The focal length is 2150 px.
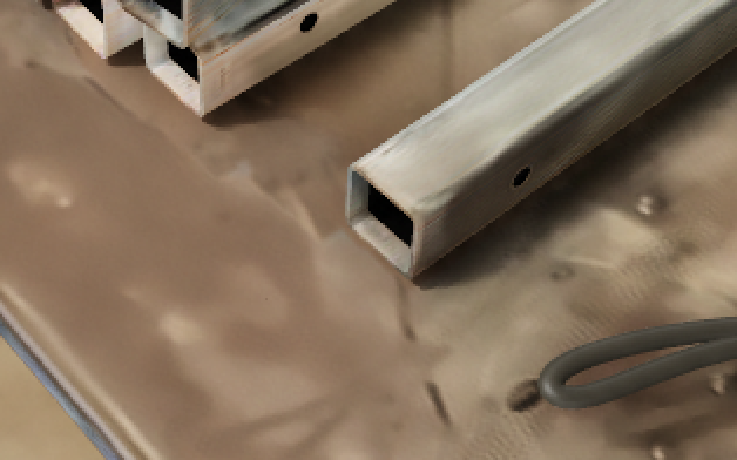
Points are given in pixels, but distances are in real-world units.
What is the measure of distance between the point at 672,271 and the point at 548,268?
20 mm

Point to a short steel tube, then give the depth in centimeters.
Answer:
[585,78], 33.8 centimeters

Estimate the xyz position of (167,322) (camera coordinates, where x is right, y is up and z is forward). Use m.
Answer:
(-0.030, -0.014, 0.324)

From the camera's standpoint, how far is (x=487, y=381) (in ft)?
1.06

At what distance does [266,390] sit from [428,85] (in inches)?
2.61

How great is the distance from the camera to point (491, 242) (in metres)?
0.34

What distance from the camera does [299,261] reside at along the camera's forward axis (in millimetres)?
333

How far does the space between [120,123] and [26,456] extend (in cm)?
94.0

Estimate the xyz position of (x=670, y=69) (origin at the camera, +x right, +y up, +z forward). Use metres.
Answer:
(0.049, 0.026, 0.349)

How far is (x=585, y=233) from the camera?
34.1cm

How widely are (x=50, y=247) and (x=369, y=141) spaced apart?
5.5cm

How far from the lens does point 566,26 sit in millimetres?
345

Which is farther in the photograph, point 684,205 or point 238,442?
point 684,205

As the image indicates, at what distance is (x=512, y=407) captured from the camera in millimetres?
320

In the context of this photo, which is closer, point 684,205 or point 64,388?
point 64,388

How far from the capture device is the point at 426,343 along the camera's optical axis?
0.33m

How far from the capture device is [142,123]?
34.7 cm
